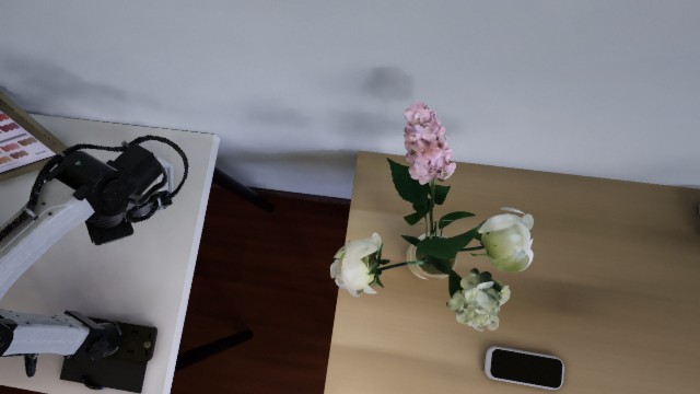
the phone at (x=544, y=373) depth (from camera) = 871 millimetres
camera range to the hydrangea at (x=487, y=298) = 630 millimetres
camera range to the pink flower stem at (x=439, y=155) = 580 millimetres
the white rose at (x=364, y=264) camera depth = 705 millimetres
distance from camera to point (x=141, y=181) = 747 millimetres
